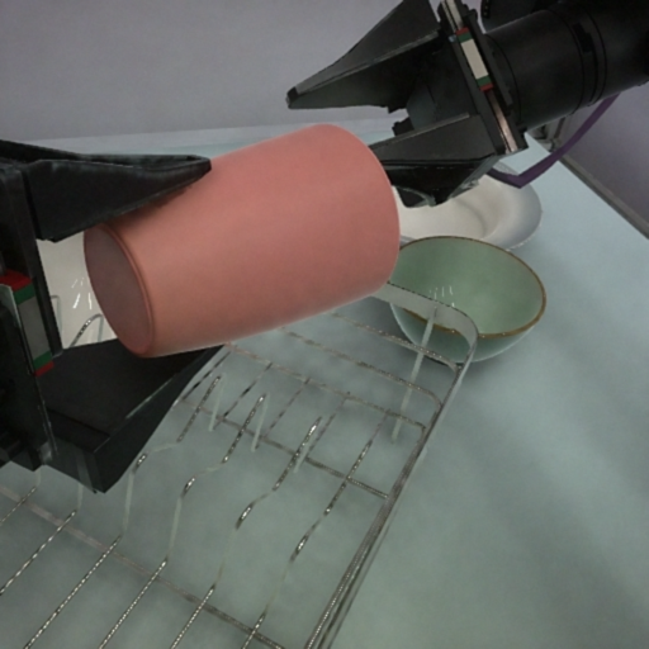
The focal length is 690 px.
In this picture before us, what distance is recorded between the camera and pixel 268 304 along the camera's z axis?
0.251 metres

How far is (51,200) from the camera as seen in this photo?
0.190m

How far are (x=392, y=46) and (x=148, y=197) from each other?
157 millimetres

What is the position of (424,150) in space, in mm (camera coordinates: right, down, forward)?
(46, -80, 318)

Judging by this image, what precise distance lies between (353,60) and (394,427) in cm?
24.3

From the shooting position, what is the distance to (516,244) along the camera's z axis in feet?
1.956

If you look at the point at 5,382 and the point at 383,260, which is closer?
the point at 5,382

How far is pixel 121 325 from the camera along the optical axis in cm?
25.5

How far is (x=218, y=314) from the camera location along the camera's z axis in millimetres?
241

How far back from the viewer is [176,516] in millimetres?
331

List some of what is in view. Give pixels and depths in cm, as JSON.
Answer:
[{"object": "silver wire dish rack", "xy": [391, 511], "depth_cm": 30.0}, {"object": "pink cup", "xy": [274, 233], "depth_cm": 24.3}]

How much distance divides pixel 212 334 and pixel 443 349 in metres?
0.276

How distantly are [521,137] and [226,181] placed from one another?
0.166 metres

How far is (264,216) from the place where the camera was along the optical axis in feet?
0.795

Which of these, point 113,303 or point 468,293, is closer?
point 113,303

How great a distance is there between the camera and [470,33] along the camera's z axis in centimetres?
32.7

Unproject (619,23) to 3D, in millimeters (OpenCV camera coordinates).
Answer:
(150, -153, 351)

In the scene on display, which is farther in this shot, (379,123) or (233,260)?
(379,123)
